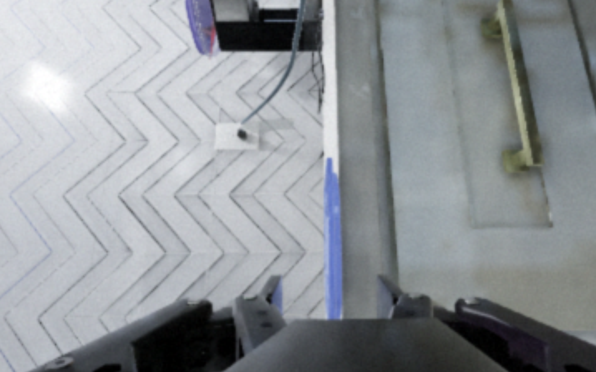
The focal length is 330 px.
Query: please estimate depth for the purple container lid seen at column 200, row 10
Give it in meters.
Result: 0.737 m.
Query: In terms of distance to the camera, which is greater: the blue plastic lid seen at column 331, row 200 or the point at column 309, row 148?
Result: The point at column 309, row 148.
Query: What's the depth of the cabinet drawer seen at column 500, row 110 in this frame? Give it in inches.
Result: 10.9 in.
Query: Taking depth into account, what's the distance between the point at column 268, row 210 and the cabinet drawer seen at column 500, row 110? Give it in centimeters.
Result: 68.3 cm.
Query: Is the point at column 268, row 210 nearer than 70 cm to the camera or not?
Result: No.
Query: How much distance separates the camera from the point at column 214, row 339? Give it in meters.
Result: 0.120 m.
